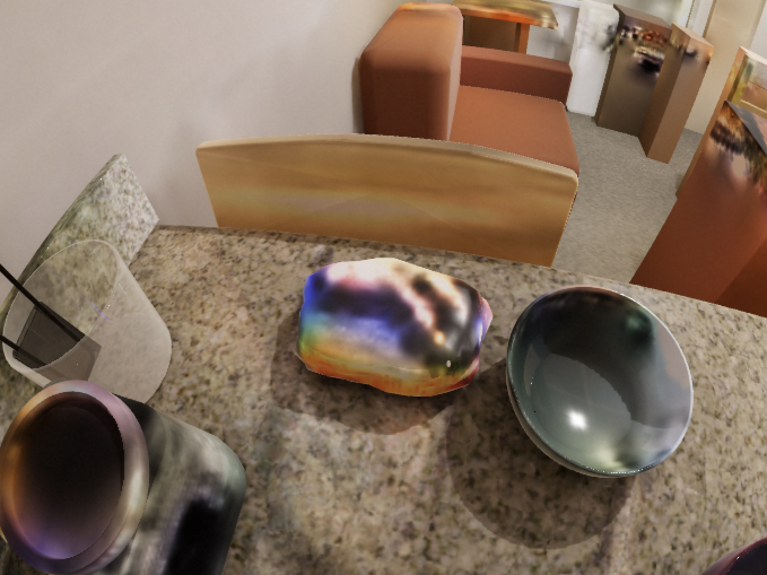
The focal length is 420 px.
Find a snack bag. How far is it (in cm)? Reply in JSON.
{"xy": [415, 312], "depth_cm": 31.5}
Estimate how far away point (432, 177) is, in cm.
38.8
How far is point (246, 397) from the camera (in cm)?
33.8
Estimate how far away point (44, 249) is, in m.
0.307
